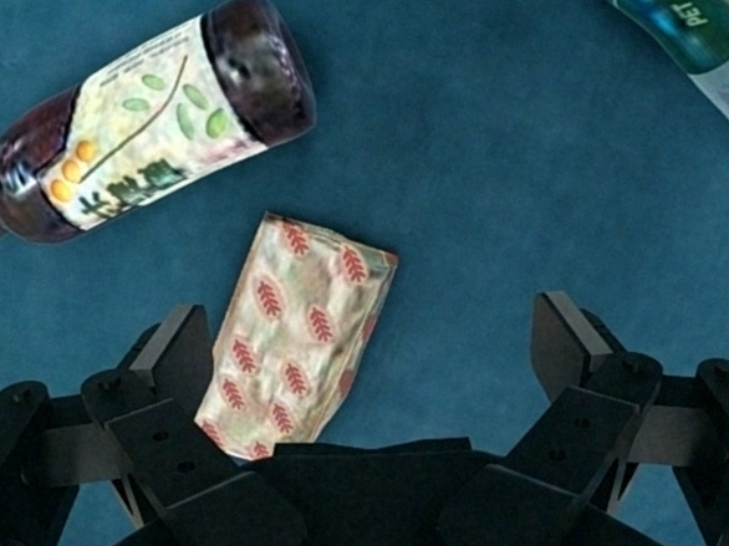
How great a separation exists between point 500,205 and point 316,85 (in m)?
0.113

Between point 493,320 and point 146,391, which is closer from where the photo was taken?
point 146,391

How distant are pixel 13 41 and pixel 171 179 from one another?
142 mm

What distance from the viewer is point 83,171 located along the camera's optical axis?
22.0 centimetres

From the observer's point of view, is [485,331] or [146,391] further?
[485,331]

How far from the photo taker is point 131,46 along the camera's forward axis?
262 millimetres

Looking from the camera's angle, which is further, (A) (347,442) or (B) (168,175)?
(A) (347,442)

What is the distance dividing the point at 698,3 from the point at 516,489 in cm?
23.2

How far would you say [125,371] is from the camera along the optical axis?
4.22 inches

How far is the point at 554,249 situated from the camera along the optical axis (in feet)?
0.988

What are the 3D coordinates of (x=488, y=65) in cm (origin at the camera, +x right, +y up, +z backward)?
(6.1, 10.2, -26.7)

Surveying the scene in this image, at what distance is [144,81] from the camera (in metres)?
0.210

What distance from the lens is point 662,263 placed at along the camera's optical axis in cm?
30.4

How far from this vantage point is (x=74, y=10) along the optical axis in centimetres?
25.4

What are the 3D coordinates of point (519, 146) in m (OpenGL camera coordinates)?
(0.079, 0.064, -0.281)

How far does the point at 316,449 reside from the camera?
0.087m

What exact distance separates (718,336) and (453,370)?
17.7 cm
